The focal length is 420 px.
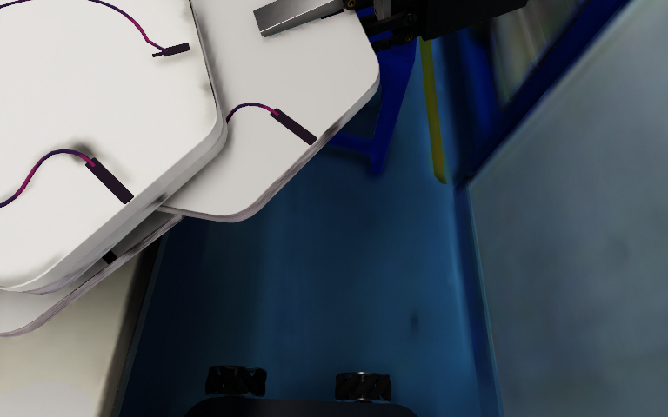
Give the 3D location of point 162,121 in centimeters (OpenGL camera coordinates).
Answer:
(-10.6, 5.4, -25.6)

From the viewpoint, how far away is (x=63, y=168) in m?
0.245

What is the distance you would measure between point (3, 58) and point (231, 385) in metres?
0.821

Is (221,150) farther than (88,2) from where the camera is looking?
No

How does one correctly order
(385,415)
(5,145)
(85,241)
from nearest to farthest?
(85,241)
(5,145)
(385,415)

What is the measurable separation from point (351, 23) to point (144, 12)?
0.484 feet

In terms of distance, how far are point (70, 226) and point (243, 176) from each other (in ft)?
0.328

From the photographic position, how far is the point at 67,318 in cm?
36.2

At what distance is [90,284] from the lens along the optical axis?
0.276 meters

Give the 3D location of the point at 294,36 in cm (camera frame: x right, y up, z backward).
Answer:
(-2.9, 12.6, -30.6)

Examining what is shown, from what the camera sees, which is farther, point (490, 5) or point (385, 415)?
point (385, 415)

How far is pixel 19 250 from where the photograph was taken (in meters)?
0.225

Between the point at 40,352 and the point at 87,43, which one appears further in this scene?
the point at 40,352

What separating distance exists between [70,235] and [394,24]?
270 millimetres

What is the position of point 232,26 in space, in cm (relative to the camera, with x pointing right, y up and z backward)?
(-7.8, 14.0, -31.9)

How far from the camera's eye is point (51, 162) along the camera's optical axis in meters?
0.247

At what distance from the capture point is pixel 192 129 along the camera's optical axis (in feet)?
0.829

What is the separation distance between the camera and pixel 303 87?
287 mm

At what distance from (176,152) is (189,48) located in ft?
0.266

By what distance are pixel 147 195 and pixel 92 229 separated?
0.110 ft

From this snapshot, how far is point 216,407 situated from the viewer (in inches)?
31.72

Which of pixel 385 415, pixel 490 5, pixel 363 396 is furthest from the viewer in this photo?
pixel 363 396

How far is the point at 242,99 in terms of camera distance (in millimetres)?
290
